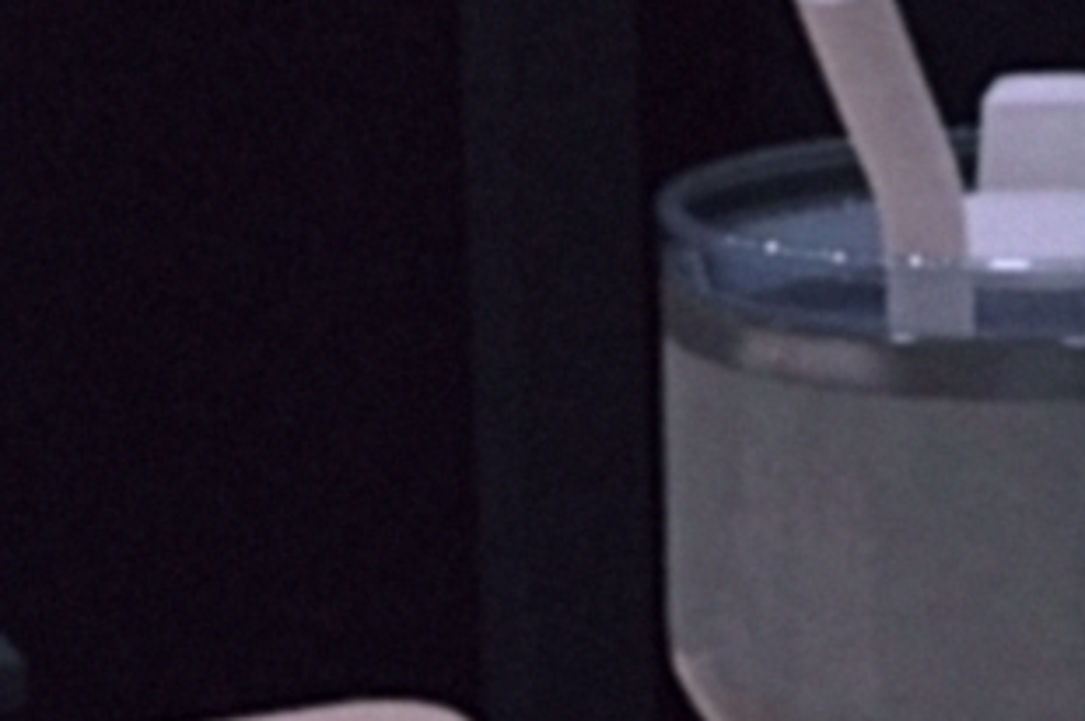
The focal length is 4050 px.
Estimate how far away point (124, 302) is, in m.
2.458
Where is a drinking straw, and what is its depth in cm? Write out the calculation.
Location: (873, 33)
Endpoints: (843, 118), (926, 89)
Apparent span = √((926 − 843)² + (118 − 89)²) = 88 px
Actual span ≈ 1.1 cm
Depth = focal length × actual span / apparent span = 4050 × 1.1 / 88 = 50.6 cm
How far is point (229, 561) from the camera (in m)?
2.524
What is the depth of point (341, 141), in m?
2.507
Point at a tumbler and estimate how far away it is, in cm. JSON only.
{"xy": [1030, 554], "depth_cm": 49.9}
